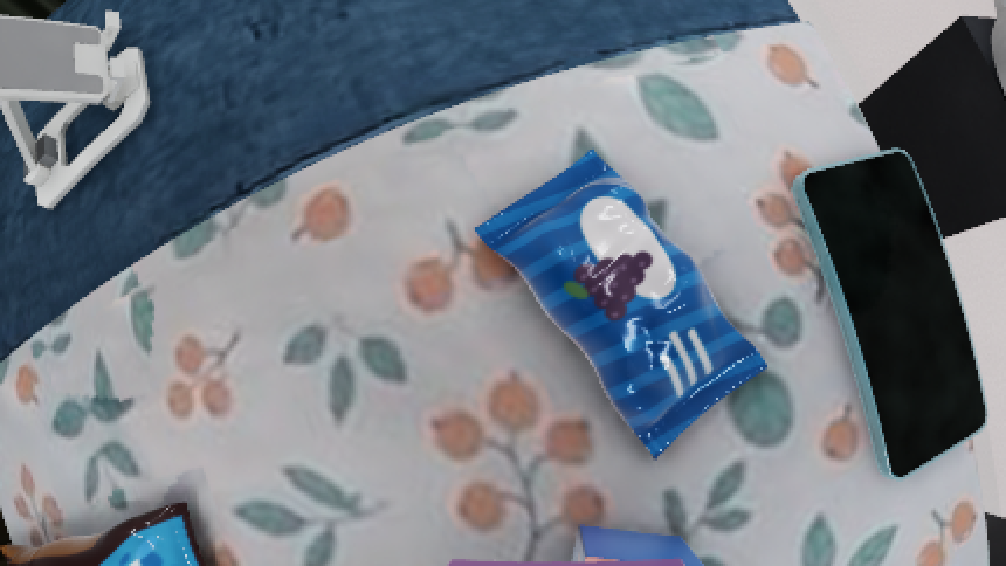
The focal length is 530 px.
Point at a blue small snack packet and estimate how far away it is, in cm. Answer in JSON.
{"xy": [614, 263], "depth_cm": 18.6}
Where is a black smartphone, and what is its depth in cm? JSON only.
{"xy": [927, 333], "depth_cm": 21.3}
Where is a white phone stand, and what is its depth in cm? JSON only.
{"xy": [50, 45], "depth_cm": 15.5}
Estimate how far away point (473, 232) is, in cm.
21.9
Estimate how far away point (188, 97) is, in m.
0.219
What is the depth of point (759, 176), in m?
0.225
